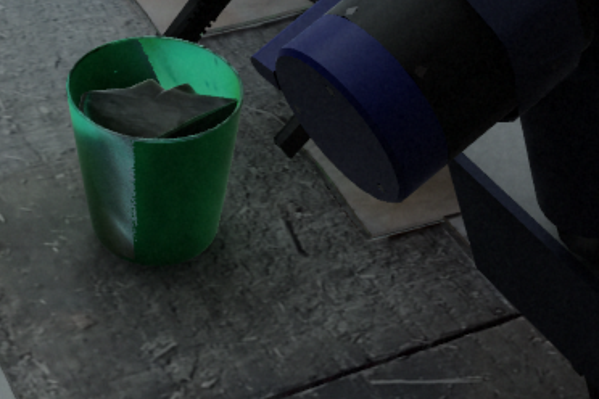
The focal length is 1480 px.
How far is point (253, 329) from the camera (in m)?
0.689
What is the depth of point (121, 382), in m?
0.658
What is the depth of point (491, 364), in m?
0.682
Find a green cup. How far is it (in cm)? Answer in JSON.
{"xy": [177, 211], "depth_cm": 68.5}
